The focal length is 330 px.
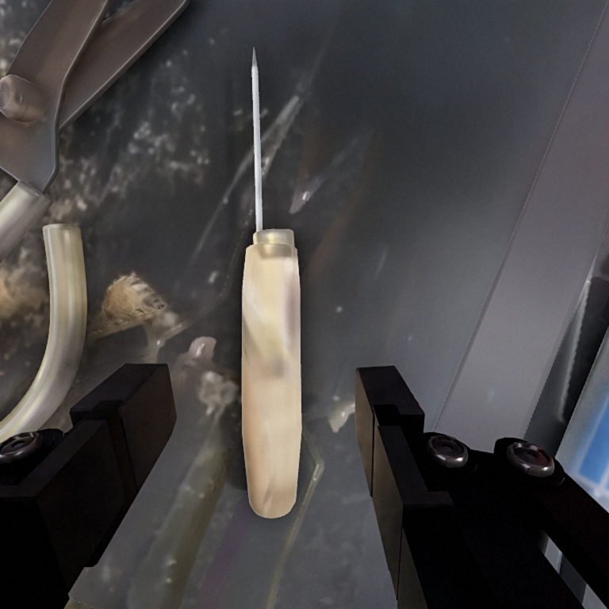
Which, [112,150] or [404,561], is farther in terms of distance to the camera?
[112,150]

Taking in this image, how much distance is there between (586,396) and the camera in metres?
0.12

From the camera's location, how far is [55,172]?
11.4 centimetres

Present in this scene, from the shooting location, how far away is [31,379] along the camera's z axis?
125 millimetres

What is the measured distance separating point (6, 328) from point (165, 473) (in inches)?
3.30

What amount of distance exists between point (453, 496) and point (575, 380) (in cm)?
13.5

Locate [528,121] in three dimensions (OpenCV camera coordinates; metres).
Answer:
(0.085, -0.070, 0.124)

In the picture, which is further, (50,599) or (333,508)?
(333,508)

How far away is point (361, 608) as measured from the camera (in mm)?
124

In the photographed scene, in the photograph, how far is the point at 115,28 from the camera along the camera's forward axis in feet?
0.38

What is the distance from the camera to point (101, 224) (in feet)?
0.42

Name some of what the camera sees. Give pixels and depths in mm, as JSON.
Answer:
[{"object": "wood handled awl", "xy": [280, 425], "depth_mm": 102}]

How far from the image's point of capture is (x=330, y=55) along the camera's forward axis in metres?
0.12

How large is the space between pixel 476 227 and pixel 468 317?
0.113 feet

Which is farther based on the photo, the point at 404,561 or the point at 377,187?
the point at 377,187

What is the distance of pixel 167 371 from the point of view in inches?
2.82

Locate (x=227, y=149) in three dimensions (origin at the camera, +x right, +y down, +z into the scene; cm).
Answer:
(-2.9, -5.8, 12.2)

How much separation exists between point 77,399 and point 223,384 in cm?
5.6
